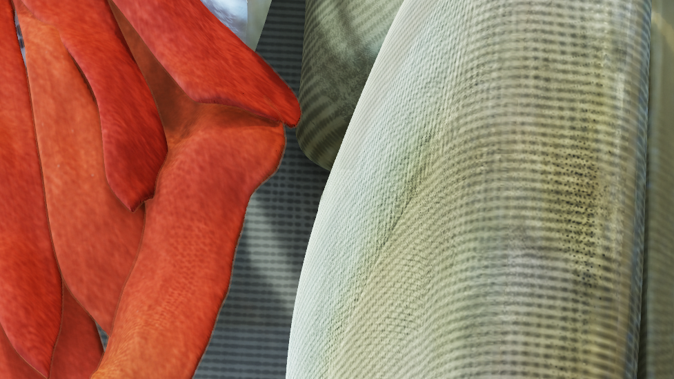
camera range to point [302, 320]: 2.2 m
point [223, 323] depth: 2.4 m
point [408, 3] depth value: 2.2 m
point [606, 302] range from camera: 1.9 m
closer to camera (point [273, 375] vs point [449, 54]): point [449, 54]
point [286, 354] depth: 2.4 m
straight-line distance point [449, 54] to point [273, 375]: 0.5 m
